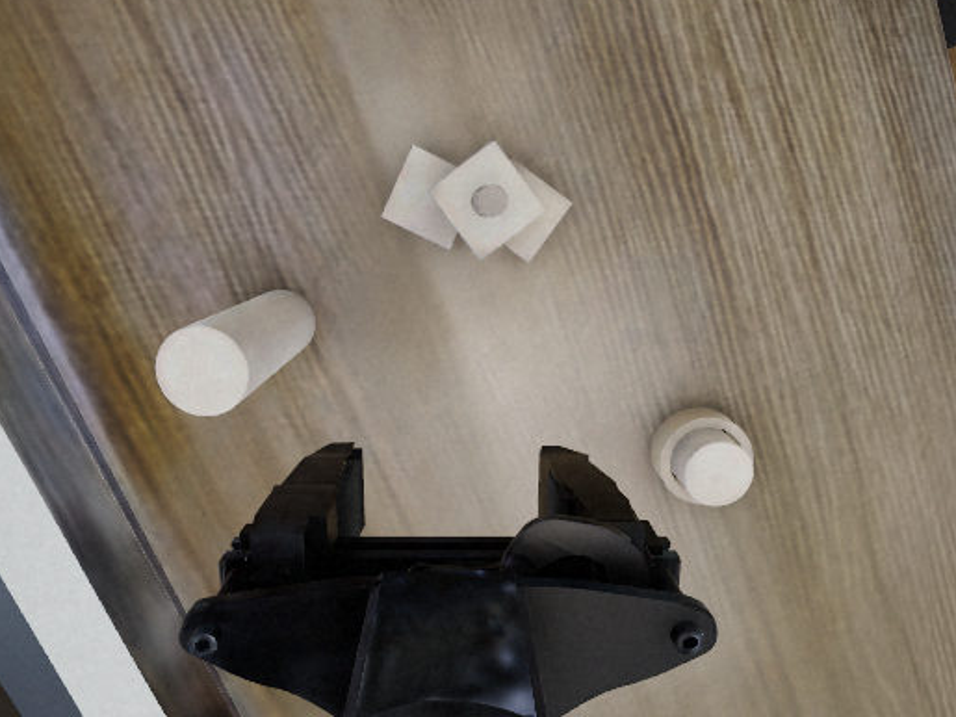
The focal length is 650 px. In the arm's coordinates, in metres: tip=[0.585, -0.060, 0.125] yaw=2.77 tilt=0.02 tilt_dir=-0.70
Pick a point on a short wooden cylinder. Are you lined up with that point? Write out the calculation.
Short wooden cylinder: pixel (715, 469)
Where the gripper would land: (457, 380)
Gap right in the picture ≈ 0.108 m
Gap up in the picture ≈ -0.030 m
Picture right, in the arm's axes = (cos(yaw), sin(yaw)) = (cos(2.77), sin(2.77)) = (-0.932, 0.363)
Picture up, in the arm's axes = (-sin(yaw), cos(yaw)) = (-0.363, -0.932)
Move = gap right · picture right + gap up · picture up = 0.108 · (-0.932, 0.363) + (-0.030) · (-0.363, -0.932) = (-0.090, 0.067) m
Target = tip + move = (0.585, -0.060) + (-0.090, 0.067) = (0.495, 0.007) m
Length of the move = √((-0.090)² + 0.067²) = 0.112 m
Lined up (within 0.02 m)? 0.112 ≥ 0.02, so no
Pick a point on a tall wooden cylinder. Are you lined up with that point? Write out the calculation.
Tall wooden cylinder: pixel (225, 357)
Where the gripper would land: (457, 380)
Gap right in the picture ≈ -0.070 m
Gap up in the picture ≈ 0.032 m
Picture right, in the arm's axes = (cos(yaw), sin(yaw)) = (cos(2.77), sin(2.77)) = (-0.932, 0.363)
Picture up, in the arm's axes = (-sin(yaw), cos(yaw)) = (-0.363, -0.932)
Move = gap right · picture right + gap up · picture up = -0.070 · (-0.932, 0.363) + 0.032 · (-0.363, -0.932) = (0.054, -0.055) m
Target = tip + move = (0.585, -0.060) + (0.054, -0.055) = (0.639, -0.115) m
Length of the move = √(0.054² + (-0.055)²) = 0.077 m
Lined up (within 0.02 m)? 0.077 ≥ 0.02, so no
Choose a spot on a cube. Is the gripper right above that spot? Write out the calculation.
Cube: pixel (494, 229)
Where the gripper would land: (457, 380)
Gap right in the picture ≈ 0.014 m
Gap up in the picture ≈ 0.069 m
Picture right, in the arm's axes = (cos(yaw), sin(yaw)) = (cos(2.77), sin(2.77)) = (-0.932, 0.363)
Picture up, in the arm's axes = (-sin(yaw), cos(yaw)) = (-0.363, -0.932)
Move = gap right · picture right + gap up · picture up = 0.014 · (-0.932, 0.363) + 0.069 · (-0.363, -0.932) = (-0.038, -0.059) m
Target = tip + move = (0.585, -0.060) + (-0.038, -0.059) = (0.547, -0.119) m
Length of the move = √((-0.038)² + (-0.059)²) = 0.070 m
Lined up (within 0.02 m)? 0.070 ≥ 0.02, so no
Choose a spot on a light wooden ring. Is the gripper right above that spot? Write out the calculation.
Light wooden ring: pixel (665, 433)
Where the gripper would land: (457, 380)
Gap right in the picture ≈ 0.094 m
Gap up in the picture ≈ -0.023 m
Picture right, in the arm's axes = (cos(yaw), sin(yaw)) = (cos(2.77), sin(2.77)) = (-0.932, 0.363)
Picture up, in the arm's axes = (-sin(yaw), cos(yaw)) = (-0.363, -0.932)
Move = gap right · picture right + gap up · picture up = 0.094 · (-0.932, 0.363) + (-0.023) · (-0.363, -0.932) = (-0.079, 0.056) m
Target = tip + move = (0.585, -0.060) + (-0.079, 0.056) = (0.506, -0.004) m
Length of the move = √((-0.079)² + 0.056²) = 0.097 m
Lined up (within 0.02 m)? 0.097 ≥ 0.02, so no
